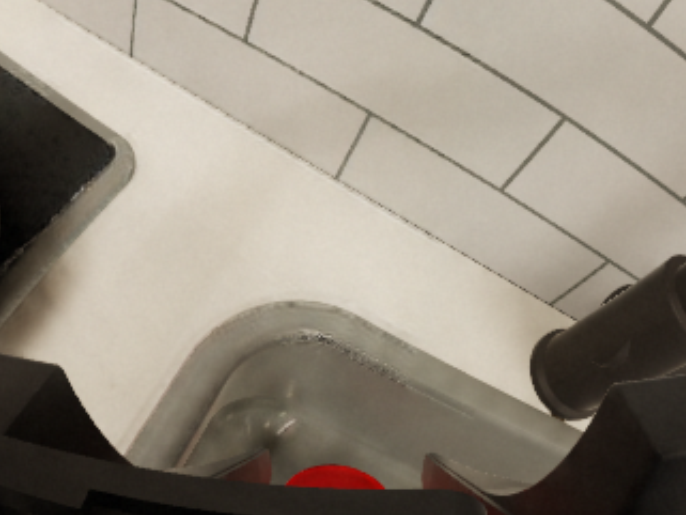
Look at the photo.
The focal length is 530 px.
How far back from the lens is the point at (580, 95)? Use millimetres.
132 millimetres
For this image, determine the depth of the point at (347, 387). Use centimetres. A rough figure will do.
18 centimetres
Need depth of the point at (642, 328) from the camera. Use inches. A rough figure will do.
5 inches
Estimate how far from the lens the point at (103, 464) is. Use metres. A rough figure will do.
0.04 metres
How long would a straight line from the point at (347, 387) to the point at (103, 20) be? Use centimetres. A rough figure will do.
17 centimetres
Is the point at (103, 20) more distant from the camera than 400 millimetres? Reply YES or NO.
NO
